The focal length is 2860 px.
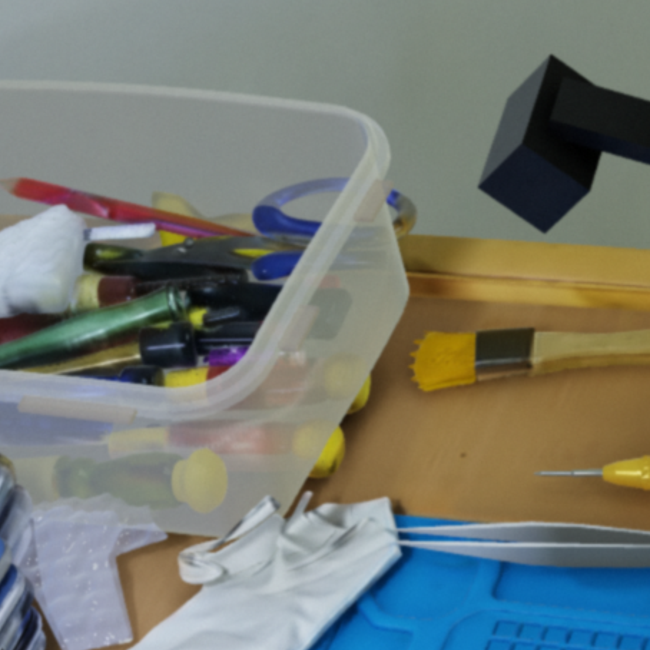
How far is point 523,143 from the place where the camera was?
0.80 metres

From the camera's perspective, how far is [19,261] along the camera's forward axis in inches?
38.46

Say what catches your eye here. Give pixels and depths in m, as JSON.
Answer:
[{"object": "off-white cloth", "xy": [264, 617], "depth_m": 0.867}, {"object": "translucent plastic packaging", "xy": [89, 547], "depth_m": 0.908}]

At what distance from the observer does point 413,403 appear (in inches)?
37.19

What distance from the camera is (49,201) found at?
1.00 m

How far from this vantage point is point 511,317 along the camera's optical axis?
968 mm

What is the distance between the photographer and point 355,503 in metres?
0.90

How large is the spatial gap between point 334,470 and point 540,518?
0.245 ft

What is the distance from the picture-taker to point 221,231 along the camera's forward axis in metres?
0.99

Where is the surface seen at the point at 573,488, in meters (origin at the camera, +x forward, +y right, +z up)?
(0.896, 0.078, -0.051)

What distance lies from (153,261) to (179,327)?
38 millimetres

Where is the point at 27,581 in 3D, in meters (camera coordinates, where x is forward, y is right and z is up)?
(0.861, -0.089, -0.077)

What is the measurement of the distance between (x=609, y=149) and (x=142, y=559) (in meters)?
0.22

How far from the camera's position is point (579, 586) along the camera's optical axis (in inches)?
33.89

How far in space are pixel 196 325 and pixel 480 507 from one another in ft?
0.42
